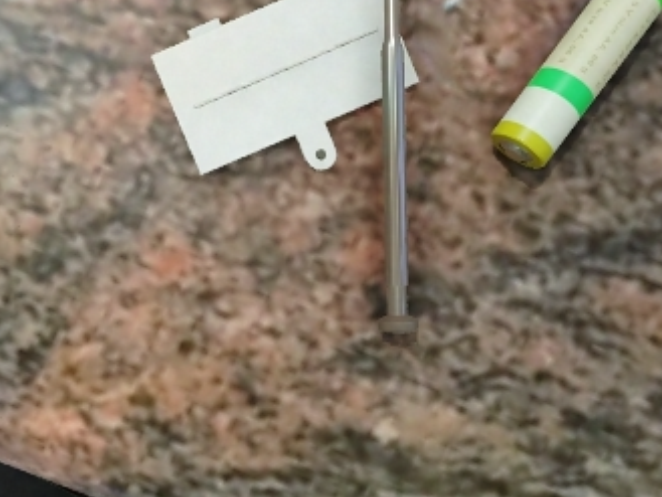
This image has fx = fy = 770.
### Give me the range from the camera to the silver screwdriver at pixel (395, 73). Give it in centimetres.
~19.0cm.

### Kindly provide the distance between the silver screwdriver at pixel (395, 73) and the white battery cover at pixel (333, 63). Give it in centimetres.
~1.5cm.

### What's the spatial distance between the spot at pixel (481, 125) and the spot at pixel (658, 266) (centimetres)?
~5.6cm.

### Distance, the spot at pixel (498, 244) to the spot at pixel (504, 79) (centimetres)?
~4.0cm.

### how far is it the spot at pixel (226, 415) to the spot at pixel (419, 353)
Give it in centimetres.
~5.0cm.

### what is distance of the spot at pixel (498, 244) to the camera
Give it in centimetres.
~20.3cm.

### Camera-to-white battery cover at pixel (333, 63) range (centimetres)?
~19.2cm.

